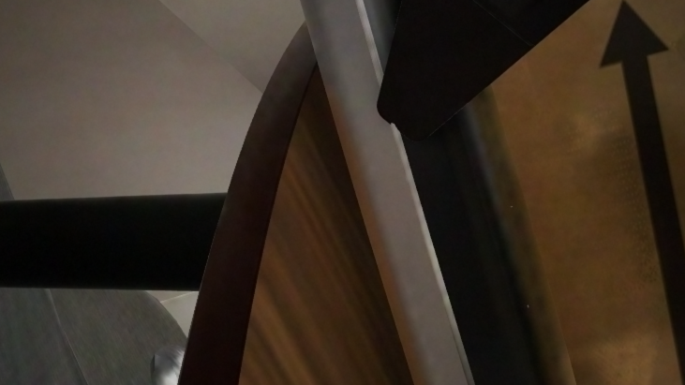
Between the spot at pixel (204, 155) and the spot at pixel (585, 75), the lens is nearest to the spot at pixel (585, 75).
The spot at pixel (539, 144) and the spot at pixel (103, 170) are 169cm apart.
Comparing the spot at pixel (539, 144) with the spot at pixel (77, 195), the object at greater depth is the spot at pixel (77, 195).
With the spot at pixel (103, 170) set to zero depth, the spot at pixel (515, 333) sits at -181cm.
